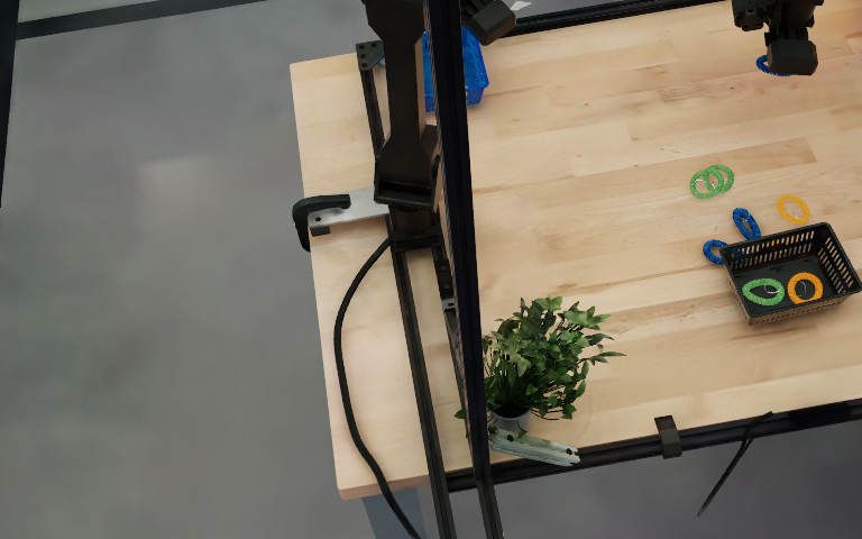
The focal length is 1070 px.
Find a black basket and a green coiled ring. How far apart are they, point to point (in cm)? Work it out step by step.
Black basket: pixel (778, 266), depth ≈ 145.9 cm
Green coiled ring: pixel (699, 173), depth ≈ 153.9 cm
Gap in the image plane ≈ 16.1 cm
Depth gap = 153.9 − 145.9 = 8.0 cm
Distance = √(gap in the image plane² + depth gap²) = √(16.1² + 8.0²) = 18.0 cm
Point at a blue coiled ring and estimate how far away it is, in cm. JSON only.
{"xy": [751, 224], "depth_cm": 149.3}
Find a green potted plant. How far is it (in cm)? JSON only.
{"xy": [528, 361], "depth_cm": 118.8}
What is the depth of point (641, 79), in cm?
166.4
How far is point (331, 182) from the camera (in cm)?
159.7
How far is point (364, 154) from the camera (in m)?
1.622
